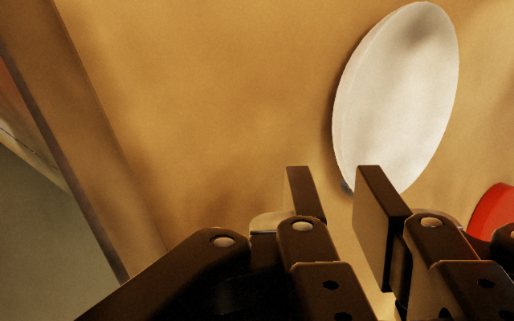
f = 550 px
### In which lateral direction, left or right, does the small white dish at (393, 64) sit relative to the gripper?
right

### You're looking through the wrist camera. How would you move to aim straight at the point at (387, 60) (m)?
right by 0.051 metres, up by 0.015 metres

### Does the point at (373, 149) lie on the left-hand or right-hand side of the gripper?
right

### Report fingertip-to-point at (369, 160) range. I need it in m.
0.129 metres

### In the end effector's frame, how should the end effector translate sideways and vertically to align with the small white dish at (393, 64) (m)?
right by 0.056 metres, up by 0.012 metres

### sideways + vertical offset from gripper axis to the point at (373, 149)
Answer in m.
right by 0.047 metres, down by 0.032 metres

